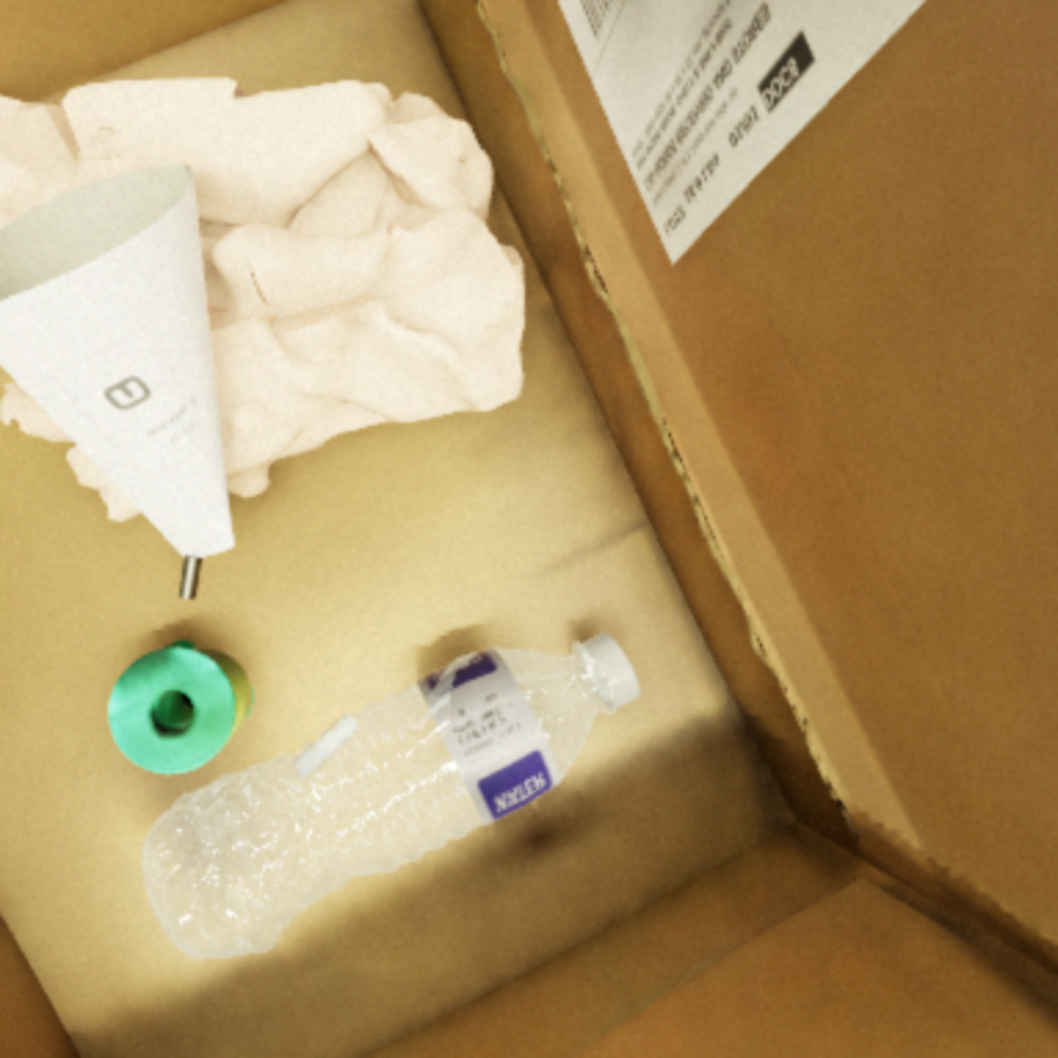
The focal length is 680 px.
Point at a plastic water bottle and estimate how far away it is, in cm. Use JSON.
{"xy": [241, 857], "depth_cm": 25.2}
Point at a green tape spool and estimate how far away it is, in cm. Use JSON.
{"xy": [133, 719], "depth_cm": 26.8}
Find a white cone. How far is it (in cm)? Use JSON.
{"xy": [75, 277], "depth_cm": 18.6}
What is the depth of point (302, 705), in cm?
31.1
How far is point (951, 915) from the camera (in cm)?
24.0
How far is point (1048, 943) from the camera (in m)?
0.192
